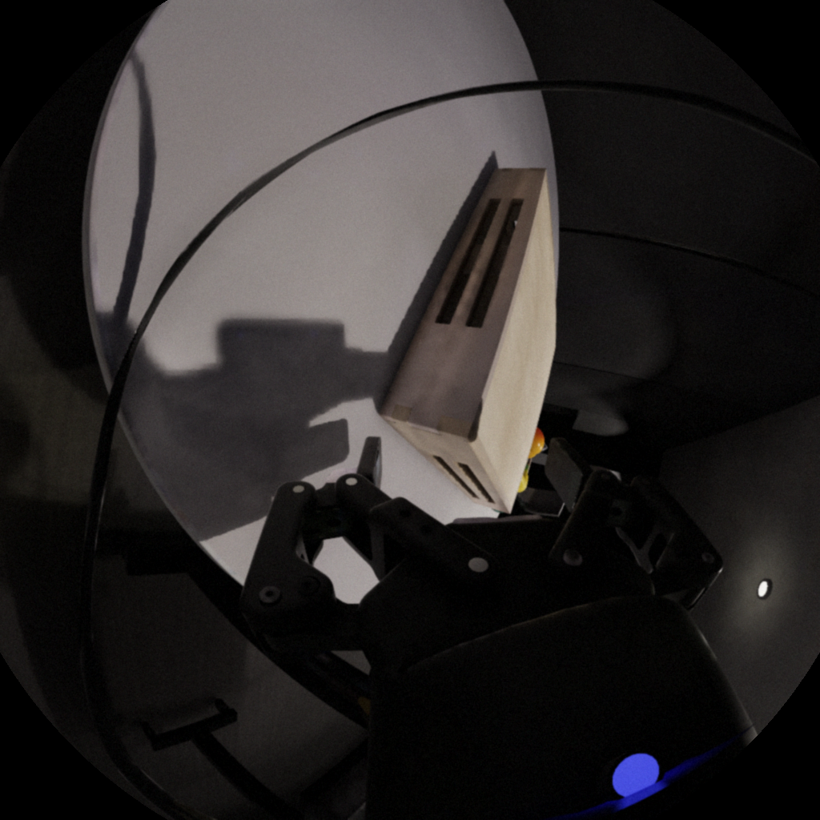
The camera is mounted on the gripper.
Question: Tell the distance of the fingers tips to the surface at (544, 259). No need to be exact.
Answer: 22 centimeters

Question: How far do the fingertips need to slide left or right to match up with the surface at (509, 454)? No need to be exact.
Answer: Right by 6 centimeters

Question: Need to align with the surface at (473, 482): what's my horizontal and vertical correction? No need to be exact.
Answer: Right by 3 centimeters / down by 9 centimeters

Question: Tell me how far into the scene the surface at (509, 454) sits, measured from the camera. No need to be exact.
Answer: 28 centimeters

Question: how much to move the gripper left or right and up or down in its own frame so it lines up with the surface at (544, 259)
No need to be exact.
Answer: Right by 10 centimeters / up by 11 centimeters

